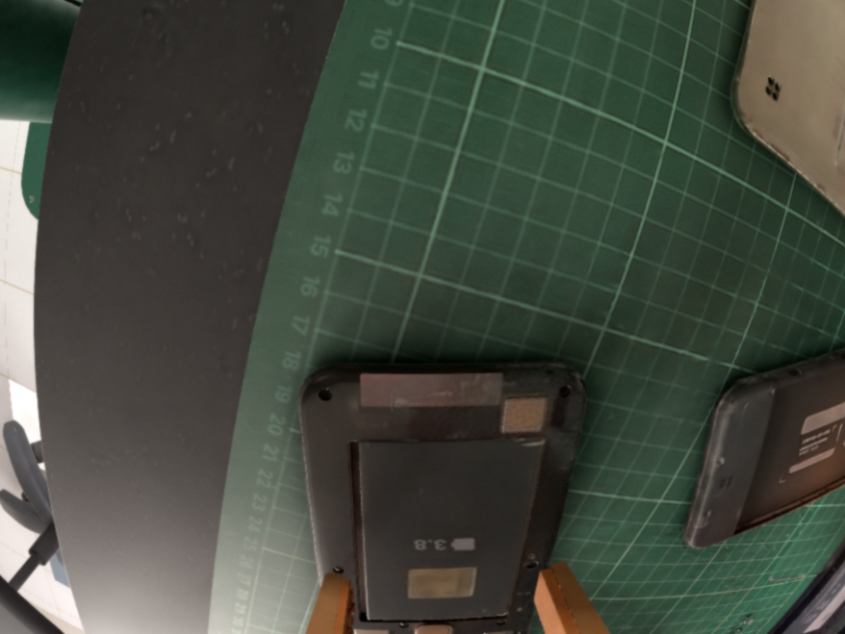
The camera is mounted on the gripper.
Please tell me how far I should go up or down in the end effector's frame to center on point (798, 177). 10.9 centimeters up.
How far must the jaws travel forward to reach the level of point (778, 560)? 3.2 centimeters.
how far is point (798, 177) off the gripper centerline, left or right? 10.7 centimeters right.
In the gripper's camera frame: up or down to point at point (778, 560)? Down.
Point (778, 560), left of the hand or right of it? Right.
After going 3 centimeters forward, am I still short of point (468, 269)? No.
